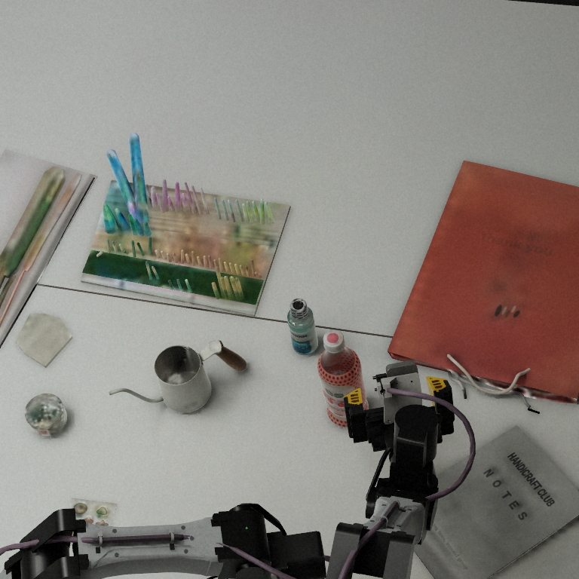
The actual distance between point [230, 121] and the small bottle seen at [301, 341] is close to 0.5m.
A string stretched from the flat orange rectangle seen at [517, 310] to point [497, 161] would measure 0.3m.
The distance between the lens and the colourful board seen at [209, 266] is 2.5m.
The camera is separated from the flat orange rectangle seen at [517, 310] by 2.4m.
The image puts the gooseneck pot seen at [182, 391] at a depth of 2.3m.
